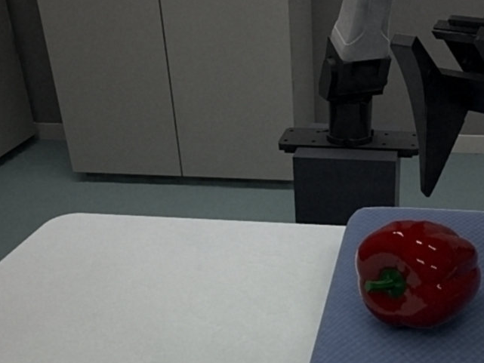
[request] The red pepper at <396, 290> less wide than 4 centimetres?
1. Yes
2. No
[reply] 2
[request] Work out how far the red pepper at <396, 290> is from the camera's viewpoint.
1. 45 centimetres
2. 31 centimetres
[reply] 1
